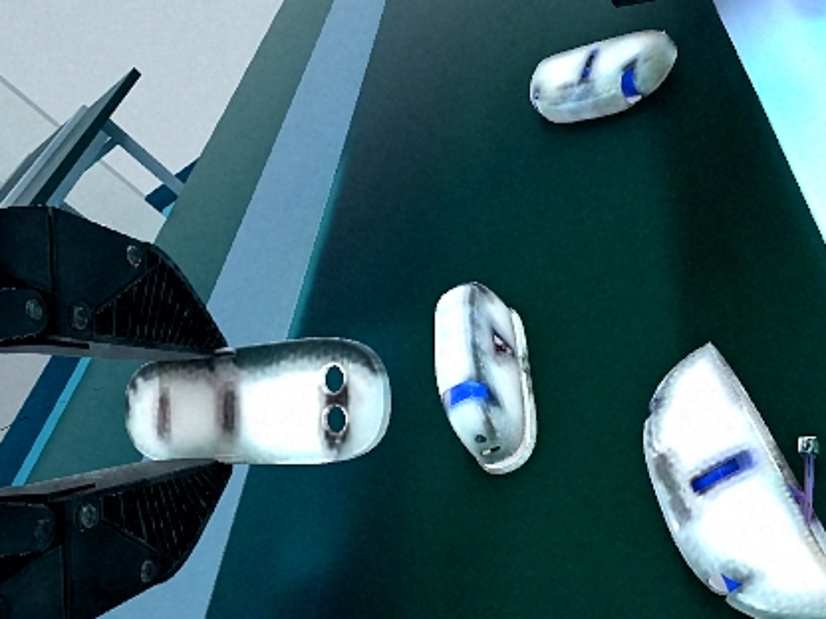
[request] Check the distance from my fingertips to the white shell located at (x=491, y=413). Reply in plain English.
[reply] 116 mm from the fingertips.
